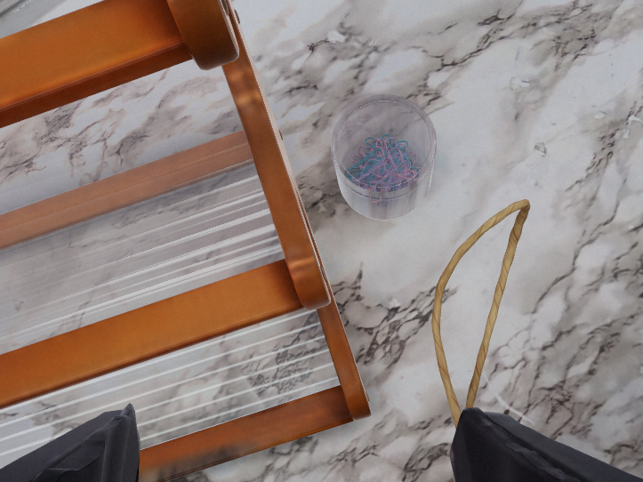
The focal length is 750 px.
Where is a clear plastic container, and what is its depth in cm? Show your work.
Location: (371, 156)
Opposite edges: (330, 146), (436, 146)
Apparent size = 436 - 330 = 106 px
Physical size ≈ 5.8 cm
Distance = focal length × physical size / apparent size = 750 × 5.8 / 106 = 41.0 cm
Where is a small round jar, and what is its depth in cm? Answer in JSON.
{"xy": [395, 209], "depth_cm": 44.3}
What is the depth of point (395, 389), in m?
0.442
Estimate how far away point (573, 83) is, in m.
0.468
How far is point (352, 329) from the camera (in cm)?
45.4
